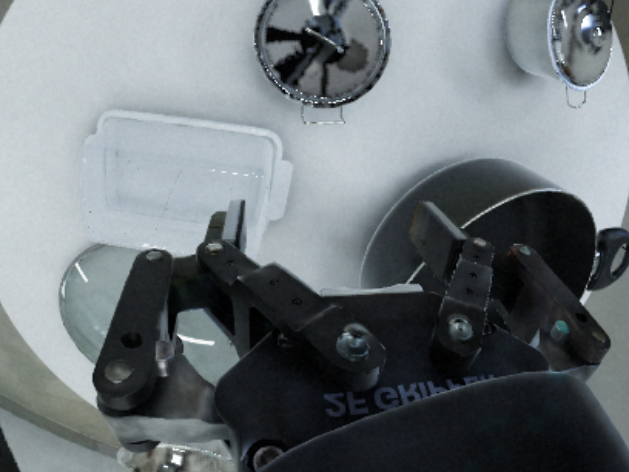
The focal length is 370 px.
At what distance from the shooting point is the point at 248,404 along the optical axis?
0.224ft

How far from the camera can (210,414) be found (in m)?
0.071

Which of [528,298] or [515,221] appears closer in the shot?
[528,298]

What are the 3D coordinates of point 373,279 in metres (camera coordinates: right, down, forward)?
(0.052, 0.039, 0.316)

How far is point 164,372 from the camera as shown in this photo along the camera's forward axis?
2.93 inches

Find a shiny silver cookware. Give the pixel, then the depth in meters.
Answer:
(295, 51), 0.230 meters

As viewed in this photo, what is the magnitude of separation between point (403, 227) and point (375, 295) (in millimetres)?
206

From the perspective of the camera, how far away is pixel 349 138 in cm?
31.0

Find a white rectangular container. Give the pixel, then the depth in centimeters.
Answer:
(279, 168), 29.2 centimeters

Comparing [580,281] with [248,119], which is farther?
[580,281]

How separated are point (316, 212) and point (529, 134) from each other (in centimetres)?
24.5

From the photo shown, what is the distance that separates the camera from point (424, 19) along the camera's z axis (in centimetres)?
26.4

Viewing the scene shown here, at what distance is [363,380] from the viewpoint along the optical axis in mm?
70

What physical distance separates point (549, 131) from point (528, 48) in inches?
4.80

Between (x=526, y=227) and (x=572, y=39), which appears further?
(x=526, y=227)

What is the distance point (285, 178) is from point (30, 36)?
10.43 inches

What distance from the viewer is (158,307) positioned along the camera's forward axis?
3.40 inches

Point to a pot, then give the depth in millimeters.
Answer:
(534, 8), 229 millimeters

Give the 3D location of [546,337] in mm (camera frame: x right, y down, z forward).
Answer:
(70, 32, 93)

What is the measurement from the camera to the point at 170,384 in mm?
74
